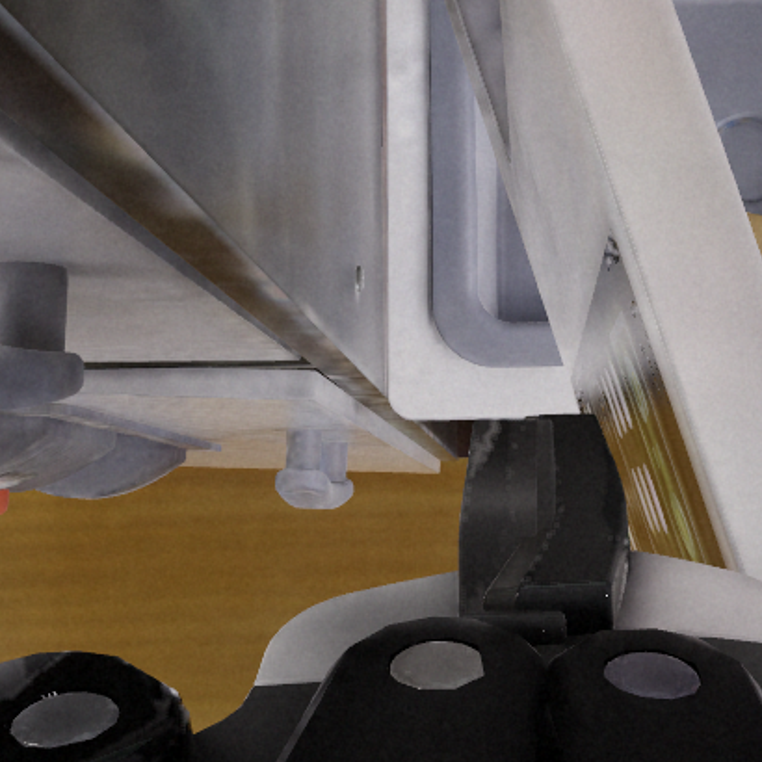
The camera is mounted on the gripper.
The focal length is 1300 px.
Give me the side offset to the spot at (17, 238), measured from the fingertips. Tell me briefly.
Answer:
Roughly 87 mm to the left for the spot at (17, 238).
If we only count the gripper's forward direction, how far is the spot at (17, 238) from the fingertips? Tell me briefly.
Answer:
Around 105 mm forward.
